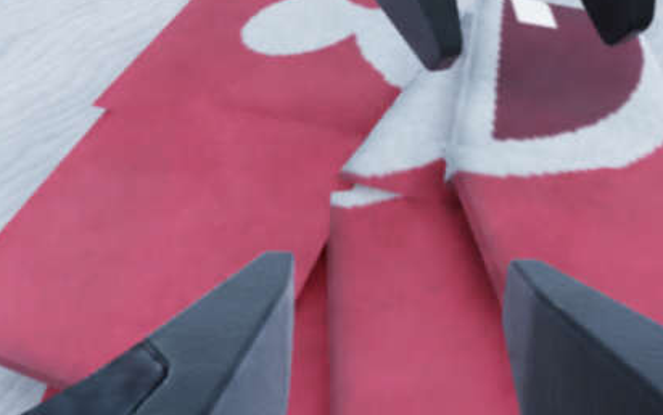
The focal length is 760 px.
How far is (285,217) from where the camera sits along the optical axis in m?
0.17

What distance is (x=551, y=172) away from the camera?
17.6cm

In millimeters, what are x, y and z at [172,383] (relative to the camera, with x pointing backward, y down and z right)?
(-65, 15, -14)

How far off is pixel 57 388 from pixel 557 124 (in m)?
0.13

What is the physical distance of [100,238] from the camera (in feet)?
0.58

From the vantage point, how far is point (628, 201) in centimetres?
17.5

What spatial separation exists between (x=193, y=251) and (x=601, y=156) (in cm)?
10.1

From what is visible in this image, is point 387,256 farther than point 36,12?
No

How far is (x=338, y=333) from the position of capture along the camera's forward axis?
15.5 centimetres

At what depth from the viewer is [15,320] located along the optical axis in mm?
163

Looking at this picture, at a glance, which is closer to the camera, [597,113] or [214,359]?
[214,359]

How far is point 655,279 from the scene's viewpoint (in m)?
0.16

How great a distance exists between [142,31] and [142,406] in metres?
0.28

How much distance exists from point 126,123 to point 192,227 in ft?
0.15

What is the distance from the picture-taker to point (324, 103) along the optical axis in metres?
0.21

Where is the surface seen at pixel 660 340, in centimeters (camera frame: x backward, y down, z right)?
(-7.8, 1.3, 3.3)

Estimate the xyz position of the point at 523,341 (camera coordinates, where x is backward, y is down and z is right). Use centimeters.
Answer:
(-9.7, 1.7, 2.4)

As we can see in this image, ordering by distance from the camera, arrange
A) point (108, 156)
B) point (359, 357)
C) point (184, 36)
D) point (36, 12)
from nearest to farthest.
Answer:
1. point (359, 357)
2. point (108, 156)
3. point (184, 36)
4. point (36, 12)

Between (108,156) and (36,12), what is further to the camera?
(36,12)

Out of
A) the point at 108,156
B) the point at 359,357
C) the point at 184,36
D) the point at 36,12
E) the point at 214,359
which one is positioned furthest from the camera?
the point at 36,12

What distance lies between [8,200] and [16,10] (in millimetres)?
125

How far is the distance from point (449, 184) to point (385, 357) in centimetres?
4.3

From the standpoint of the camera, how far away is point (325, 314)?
6.45 inches
